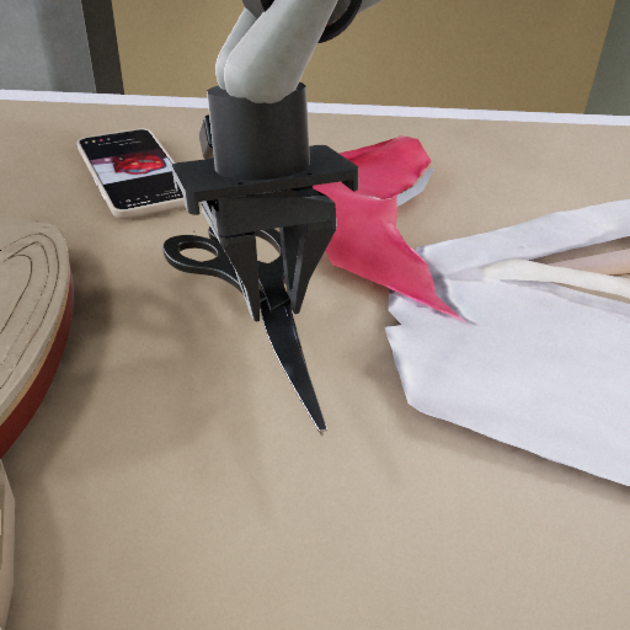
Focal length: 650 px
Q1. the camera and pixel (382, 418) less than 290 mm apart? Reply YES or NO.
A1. NO

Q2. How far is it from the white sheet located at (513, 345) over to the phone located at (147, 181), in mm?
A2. 372

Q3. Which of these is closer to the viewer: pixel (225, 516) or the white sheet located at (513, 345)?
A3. pixel (225, 516)

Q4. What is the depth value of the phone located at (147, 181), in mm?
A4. 626

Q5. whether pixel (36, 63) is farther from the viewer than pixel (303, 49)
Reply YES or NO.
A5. YES

